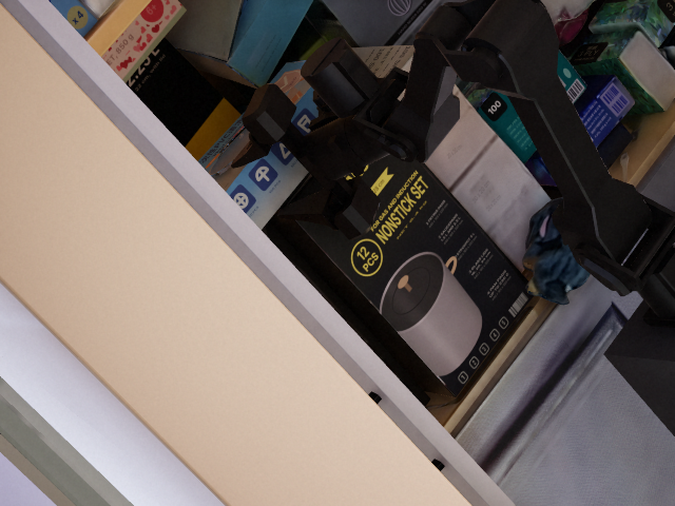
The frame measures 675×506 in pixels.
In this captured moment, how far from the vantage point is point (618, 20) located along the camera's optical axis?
8.918 ft

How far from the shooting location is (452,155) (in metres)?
2.581

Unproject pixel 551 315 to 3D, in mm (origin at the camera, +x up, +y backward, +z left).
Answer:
(-73, -2553, -249)

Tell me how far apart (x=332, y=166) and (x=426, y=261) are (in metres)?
0.268

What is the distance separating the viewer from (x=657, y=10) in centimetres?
270.1

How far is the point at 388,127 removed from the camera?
2179 mm

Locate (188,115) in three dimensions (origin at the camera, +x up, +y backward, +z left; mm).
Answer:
(165, -2625, 179)

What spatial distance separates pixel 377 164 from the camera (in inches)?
97.03

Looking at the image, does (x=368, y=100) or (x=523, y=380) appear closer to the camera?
(x=368, y=100)

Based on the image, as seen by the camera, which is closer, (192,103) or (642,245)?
(642,245)

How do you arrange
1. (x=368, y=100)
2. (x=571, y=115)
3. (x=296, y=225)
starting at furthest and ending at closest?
(x=296, y=225), (x=368, y=100), (x=571, y=115)

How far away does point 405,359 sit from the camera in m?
2.537

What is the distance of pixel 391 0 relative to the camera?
8.925ft

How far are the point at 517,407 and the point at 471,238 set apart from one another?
0.202 m

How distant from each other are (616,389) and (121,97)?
0.978 meters

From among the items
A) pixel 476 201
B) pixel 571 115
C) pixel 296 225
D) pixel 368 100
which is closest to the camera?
pixel 571 115

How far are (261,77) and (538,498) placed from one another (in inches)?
23.10

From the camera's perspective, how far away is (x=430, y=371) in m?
2.510

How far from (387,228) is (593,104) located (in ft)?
1.169

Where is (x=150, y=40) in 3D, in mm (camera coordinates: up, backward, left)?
(244, -2509, 215)

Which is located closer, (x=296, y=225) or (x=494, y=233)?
(x=296, y=225)

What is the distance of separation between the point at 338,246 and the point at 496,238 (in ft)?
0.847

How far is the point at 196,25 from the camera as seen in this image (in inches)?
101.72
